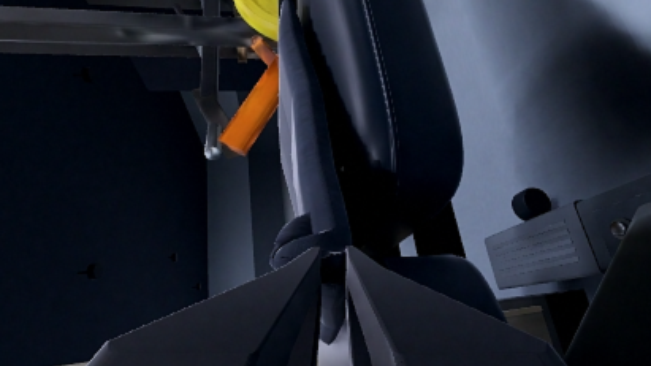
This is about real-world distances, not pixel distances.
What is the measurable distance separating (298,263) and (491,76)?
29.30 inches

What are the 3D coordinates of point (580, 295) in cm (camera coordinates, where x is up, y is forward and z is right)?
(-18.0, 46.9, 40.5)

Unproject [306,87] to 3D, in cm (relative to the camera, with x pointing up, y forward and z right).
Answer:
(4.4, 15.8, -0.9)

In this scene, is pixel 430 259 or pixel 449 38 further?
pixel 449 38

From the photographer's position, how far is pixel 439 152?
142 millimetres

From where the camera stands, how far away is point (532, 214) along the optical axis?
0.506m

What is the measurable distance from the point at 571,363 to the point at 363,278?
0.297 metres

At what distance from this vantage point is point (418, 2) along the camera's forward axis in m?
0.177

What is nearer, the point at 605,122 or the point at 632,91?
the point at 632,91

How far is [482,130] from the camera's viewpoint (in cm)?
71.3

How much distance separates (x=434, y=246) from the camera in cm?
17.0

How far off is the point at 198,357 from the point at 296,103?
0.135 meters

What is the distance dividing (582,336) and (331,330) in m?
0.246

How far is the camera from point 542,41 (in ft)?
1.826

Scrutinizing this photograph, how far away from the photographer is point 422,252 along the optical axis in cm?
18.3

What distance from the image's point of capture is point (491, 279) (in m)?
0.685

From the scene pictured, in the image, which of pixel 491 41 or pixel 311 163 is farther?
pixel 491 41

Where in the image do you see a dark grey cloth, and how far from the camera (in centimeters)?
(323, 228), 10.7 centimeters
